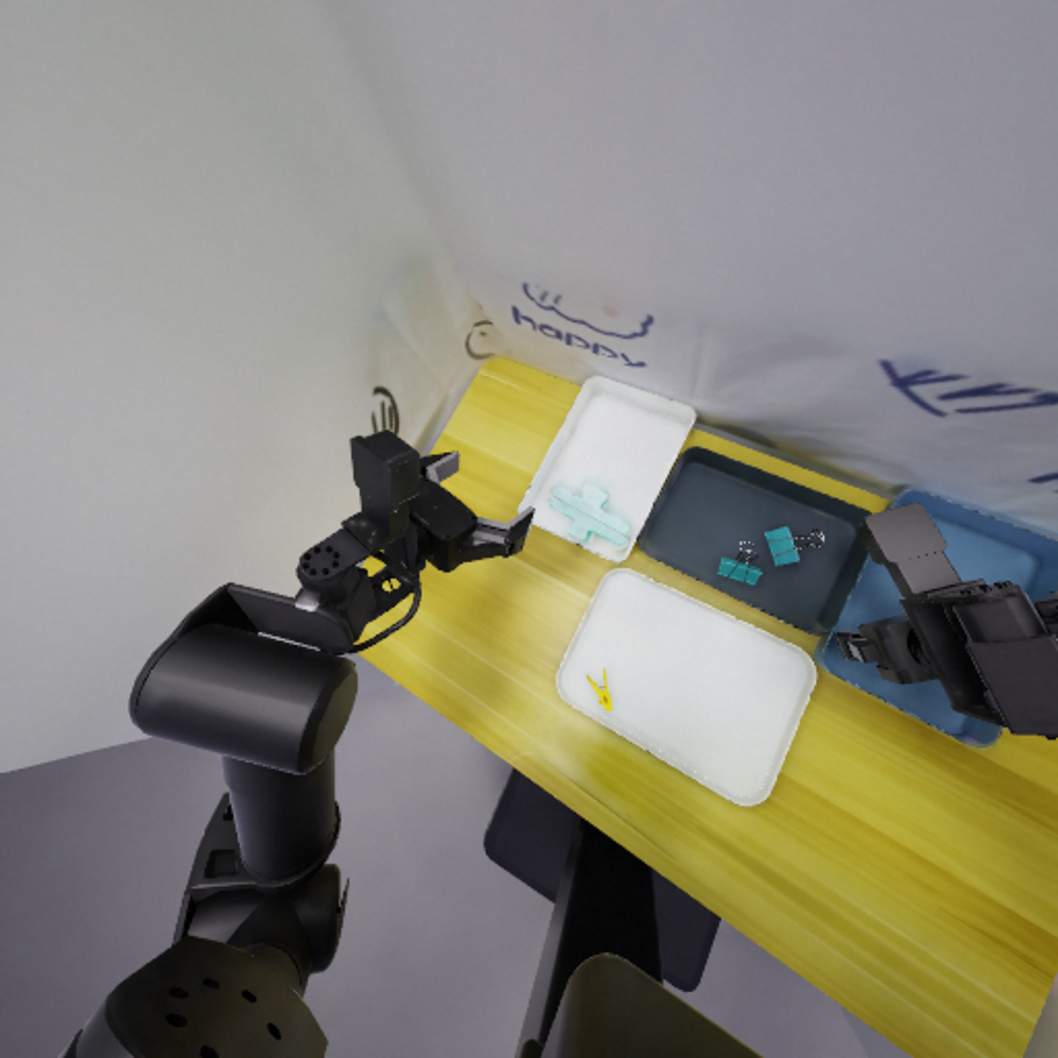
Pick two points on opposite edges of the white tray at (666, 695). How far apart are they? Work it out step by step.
Actual size ≈ 22.3 cm
Edge pixels: (652, 754), (723, 611)
Size in pixels = √((723 − 652)² + (754 − 611)²) = 160 px
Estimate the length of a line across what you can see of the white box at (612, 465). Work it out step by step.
Actual size ≈ 19.0 cm
Edge pixels: (555, 437), (660, 489)
Size in pixels = √((660 − 555)² + (489 − 437)²) = 117 px
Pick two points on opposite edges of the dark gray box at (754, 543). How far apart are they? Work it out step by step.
Actual size ≈ 18.7 cm
Edge pixels: (730, 597), (785, 477)
Size in pixels = √((785 − 730)² + (597 − 477)²) = 132 px
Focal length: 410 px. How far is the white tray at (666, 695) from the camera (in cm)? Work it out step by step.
Depth = focal length × actual size ÷ size in pixels = 410 × 22.3 ÷ 160 = 57.1 cm
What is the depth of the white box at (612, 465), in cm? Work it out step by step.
Depth = focal length × actual size ÷ size in pixels = 410 × 19.0 ÷ 117 = 66.6 cm
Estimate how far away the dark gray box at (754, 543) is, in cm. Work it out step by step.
Depth = focal length × actual size ÷ size in pixels = 410 × 18.7 ÷ 132 = 58.1 cm
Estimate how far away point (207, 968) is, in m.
0.179
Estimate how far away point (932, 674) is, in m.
0.354
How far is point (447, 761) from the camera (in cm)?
135.3
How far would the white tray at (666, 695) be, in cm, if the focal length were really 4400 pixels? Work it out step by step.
Depth = focal length × actual size ÷ size in pixels = 4400 × 22.3 ÷ 160 = 613.2 cm
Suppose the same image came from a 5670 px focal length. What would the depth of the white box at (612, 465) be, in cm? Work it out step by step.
Depth = focal length × actual size ÷ size in pixels = 5670 × 19.0 ÷ 117 = 920.8 cm
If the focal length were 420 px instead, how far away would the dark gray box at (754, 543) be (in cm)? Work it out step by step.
Depth = focal length × actual size ÷ size in pixels = 420 × 18.7 ÷ 132 = 59.5 cm
